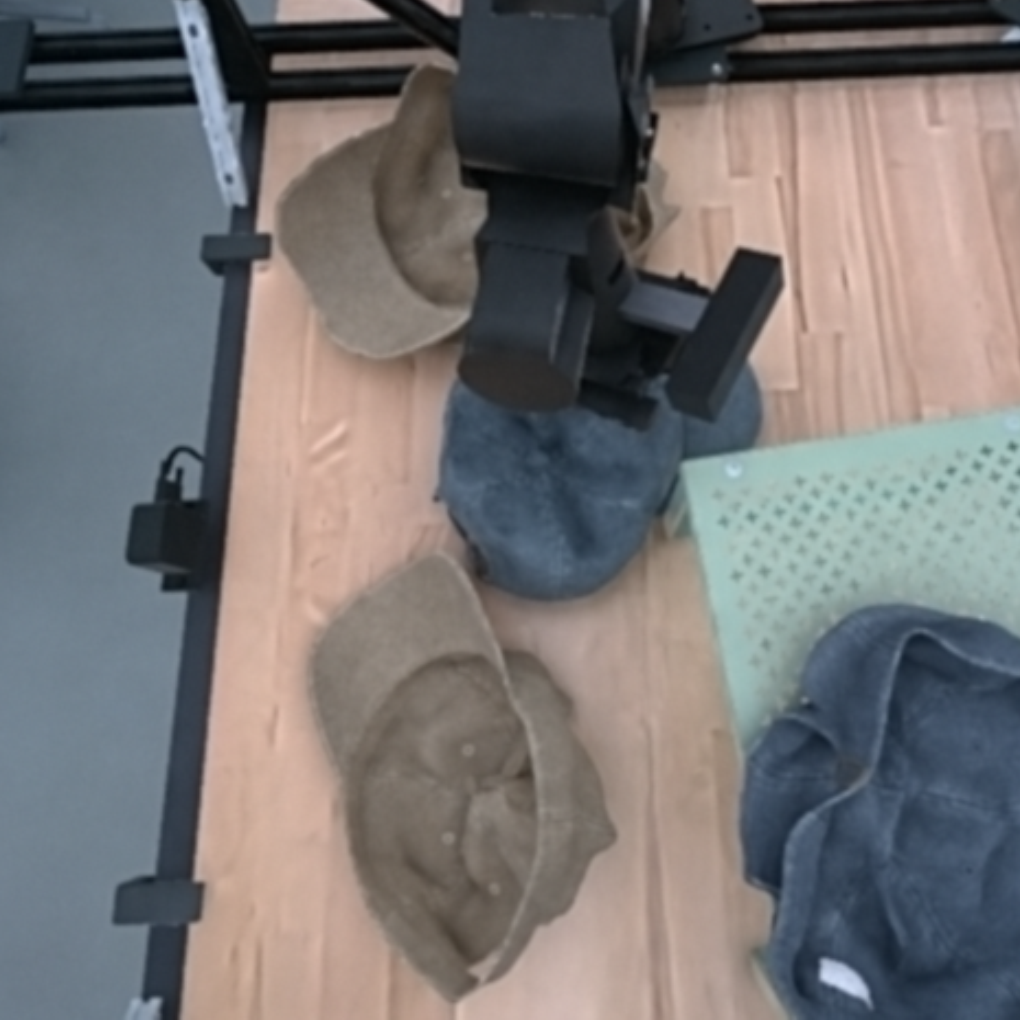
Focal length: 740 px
**40 cm wide hole, the tan cap at x=420, y=746 pass or not**
yes

**distance from camera to the tan cap at x=420, y=746? Round it.**
About 53 cm from the camera.

**What's the z-distance of the green perforated shelf at x=729, y=619 from the camera? Round it.**
Around 41 cm.

